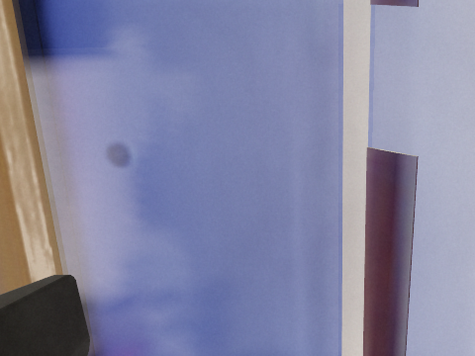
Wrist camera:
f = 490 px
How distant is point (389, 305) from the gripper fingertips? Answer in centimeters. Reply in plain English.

2.3 cm in a straight line.

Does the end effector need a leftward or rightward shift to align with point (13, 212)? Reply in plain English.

left

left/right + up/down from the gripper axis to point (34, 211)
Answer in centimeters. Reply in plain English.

Move the gripper 10.9 cm to the left and 4.3 cm down.

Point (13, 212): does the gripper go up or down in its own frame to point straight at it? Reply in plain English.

Move down.

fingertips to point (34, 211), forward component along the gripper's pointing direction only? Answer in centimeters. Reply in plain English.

That'd be 11.2 cm.

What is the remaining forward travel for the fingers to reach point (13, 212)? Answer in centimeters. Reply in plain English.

About 11.2 cm, forward only.

